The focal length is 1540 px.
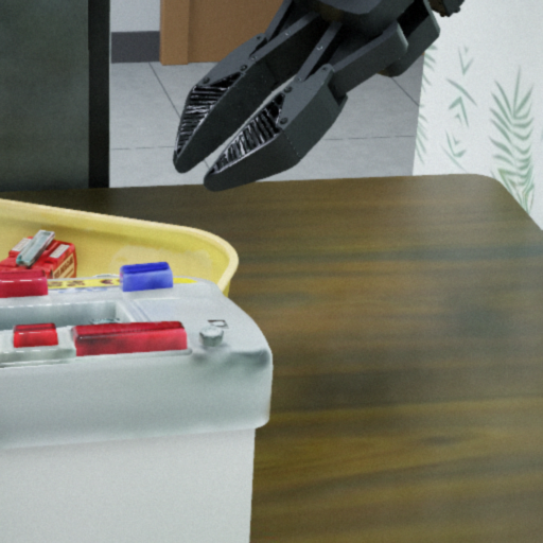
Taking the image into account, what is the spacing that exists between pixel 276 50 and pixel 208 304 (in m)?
0.172

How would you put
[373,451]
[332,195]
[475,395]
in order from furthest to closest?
[332,195] → [475,395] → [373,451]

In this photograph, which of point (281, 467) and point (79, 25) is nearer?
point (281, 467)

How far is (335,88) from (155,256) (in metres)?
0.291

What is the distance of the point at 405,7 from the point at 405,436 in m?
0.286

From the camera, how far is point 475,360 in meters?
1.110

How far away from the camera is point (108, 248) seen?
114.8cm

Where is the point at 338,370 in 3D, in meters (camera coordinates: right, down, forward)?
(0.047, 0.070, 1.086)

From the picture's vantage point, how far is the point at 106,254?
1.150 meters

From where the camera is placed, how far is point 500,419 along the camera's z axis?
103.7cm

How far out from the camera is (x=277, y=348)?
1110mm

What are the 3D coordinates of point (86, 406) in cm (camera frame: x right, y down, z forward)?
(-9.1, 6.7, 76.1)

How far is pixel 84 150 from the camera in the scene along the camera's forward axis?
137.6cm

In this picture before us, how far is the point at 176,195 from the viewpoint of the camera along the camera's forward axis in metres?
1.349

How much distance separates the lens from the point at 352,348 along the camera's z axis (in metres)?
1.116

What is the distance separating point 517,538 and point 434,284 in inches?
13.23

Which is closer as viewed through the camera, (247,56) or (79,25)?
(247,56)

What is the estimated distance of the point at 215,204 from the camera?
4.386 feet

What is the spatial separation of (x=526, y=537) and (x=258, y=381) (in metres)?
0.235

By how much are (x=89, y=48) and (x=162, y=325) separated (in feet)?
2.028

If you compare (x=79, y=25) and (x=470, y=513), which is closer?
(x=470, y=513)

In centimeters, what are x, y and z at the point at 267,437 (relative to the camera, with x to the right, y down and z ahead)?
(-0.2, 10.8, 100.2)

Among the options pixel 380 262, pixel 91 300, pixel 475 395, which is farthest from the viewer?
pixel 380 262
